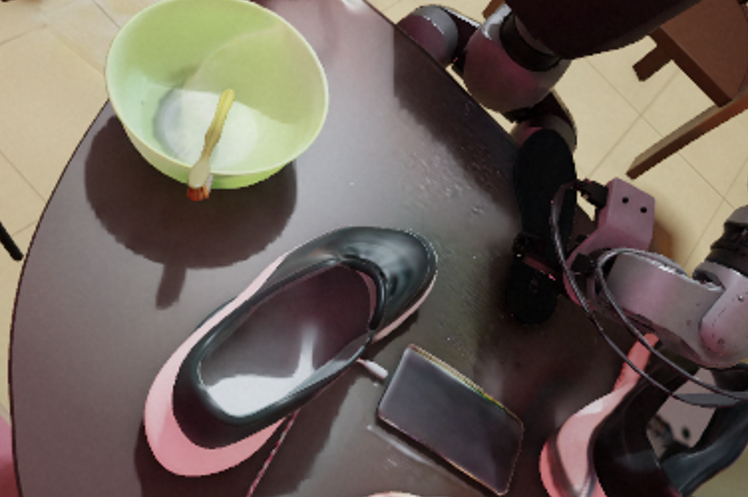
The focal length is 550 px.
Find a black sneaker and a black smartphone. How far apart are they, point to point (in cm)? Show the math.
Black sneaker: pixel (303, 303), depth ~ 48.6 cm
Black smartphone: pixel (462, 416), depth ~ 52.1 cm
Difference in the image plane ~ 18.4 cm
Depth difference = 52.1 - 48.6 = 3.5 cm
Straight-line distance = sqrt(difference in the image plane**2 + depth difference**2) = sqrt(18.4**2 + 3.5**2) = 18.7 cm
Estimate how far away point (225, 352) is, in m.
0.437
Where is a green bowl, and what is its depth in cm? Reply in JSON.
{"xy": [193, 48], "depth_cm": 55.1}
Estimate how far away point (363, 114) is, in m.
0.628
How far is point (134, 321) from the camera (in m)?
0.467
